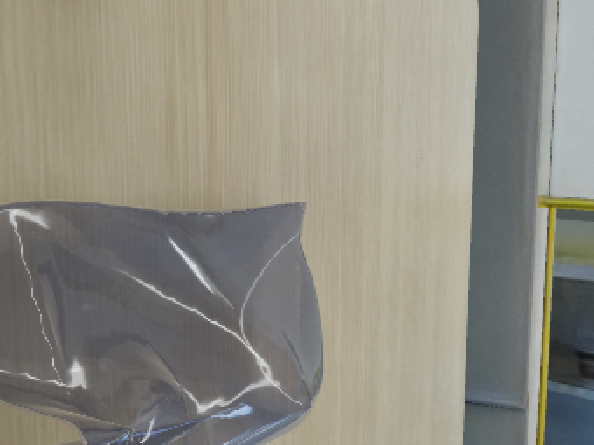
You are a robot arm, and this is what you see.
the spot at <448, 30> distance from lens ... 59 centimetres
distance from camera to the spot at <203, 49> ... 22 centimetres
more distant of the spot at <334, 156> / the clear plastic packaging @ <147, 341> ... the spot at <334, 156>
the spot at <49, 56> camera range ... 16 centimetres
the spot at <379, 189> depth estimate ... 43 centimetres
